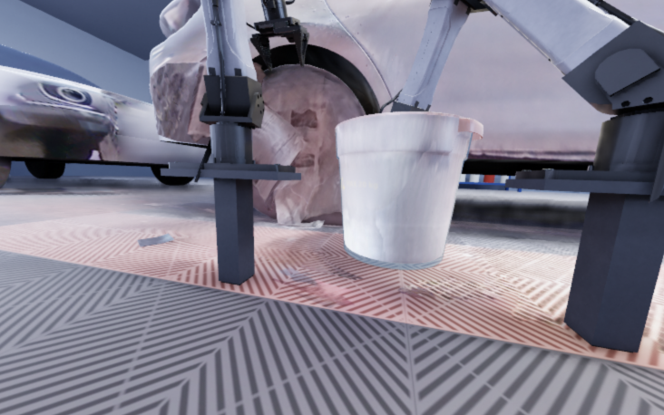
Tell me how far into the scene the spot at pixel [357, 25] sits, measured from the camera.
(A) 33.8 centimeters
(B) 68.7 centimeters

B

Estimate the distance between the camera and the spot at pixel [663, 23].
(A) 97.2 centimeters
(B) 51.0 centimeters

B

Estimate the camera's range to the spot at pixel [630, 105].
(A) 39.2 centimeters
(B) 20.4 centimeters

B

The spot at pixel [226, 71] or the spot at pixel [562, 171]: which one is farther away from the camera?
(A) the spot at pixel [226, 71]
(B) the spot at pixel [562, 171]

A

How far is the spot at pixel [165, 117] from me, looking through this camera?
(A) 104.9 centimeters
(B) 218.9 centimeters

A

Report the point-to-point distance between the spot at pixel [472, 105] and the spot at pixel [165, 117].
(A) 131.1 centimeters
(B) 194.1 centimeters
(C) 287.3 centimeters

A

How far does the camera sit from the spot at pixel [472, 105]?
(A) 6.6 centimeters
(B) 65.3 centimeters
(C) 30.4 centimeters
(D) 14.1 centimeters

B

